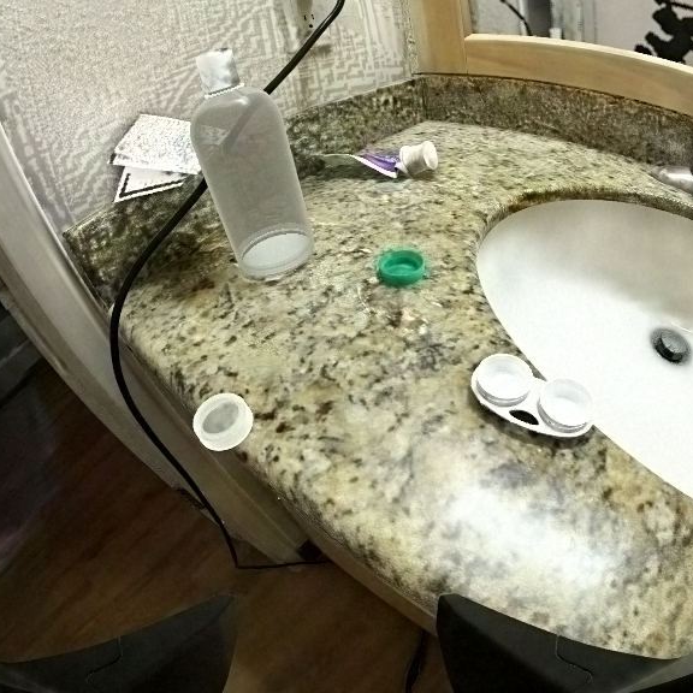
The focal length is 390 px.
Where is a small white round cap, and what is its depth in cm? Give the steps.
Position in the image: (225, 427)
Endpoints: (199, 439), (246, 404)
Span in the image = sqrt((246 - 199)^2 + (439 - 404)^2) = 59 px
True span: about 3.0 cm
Distance from the camera = focal length * true span / span in the image = 390 * 3.0 / 59 = 19.8 cm
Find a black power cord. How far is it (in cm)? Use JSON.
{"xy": [129, 277], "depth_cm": 26.9}
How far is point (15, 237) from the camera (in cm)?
23.1
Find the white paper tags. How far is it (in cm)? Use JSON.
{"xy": [163, 153], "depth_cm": 26.7}
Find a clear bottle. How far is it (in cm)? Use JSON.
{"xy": [235, 134], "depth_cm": 20.6}
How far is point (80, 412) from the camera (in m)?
1.45
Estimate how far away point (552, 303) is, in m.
0.38
